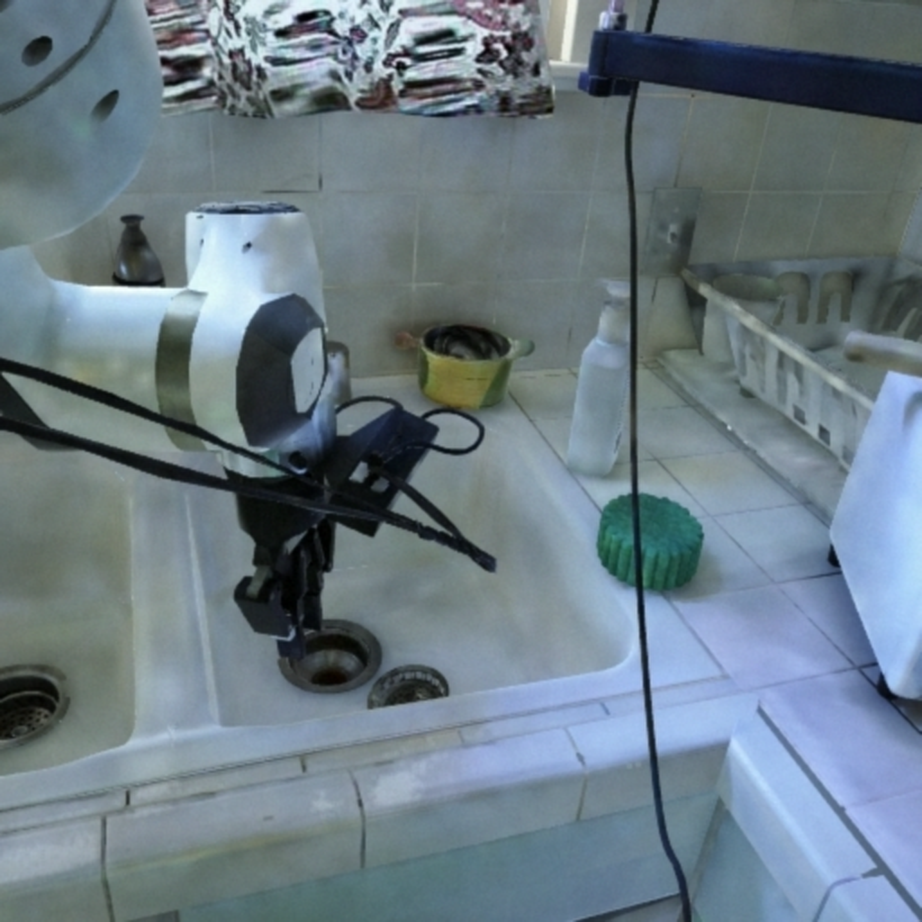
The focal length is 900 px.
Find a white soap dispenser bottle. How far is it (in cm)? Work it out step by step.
Position in the image: (604, 429)
Endpoints: (590, 474), (610, 344)
Size in the image = sqrt((610 - 590)^2 + (474 - 344)^2) = 132 px
True size: about 14.2 cm
Depth = focal length * true size / size in the image = 900 * 14.2 / 132 = 96.8 cm
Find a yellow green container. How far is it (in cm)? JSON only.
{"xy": [492, 389], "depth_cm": 104.4}
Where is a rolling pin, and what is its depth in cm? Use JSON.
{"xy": [892, 359], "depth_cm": 68.6}
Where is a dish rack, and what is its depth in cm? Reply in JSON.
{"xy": [724, 328], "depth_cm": 114.1}
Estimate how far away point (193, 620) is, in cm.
76.0
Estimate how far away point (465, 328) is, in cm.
110.5
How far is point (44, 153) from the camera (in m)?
0.289
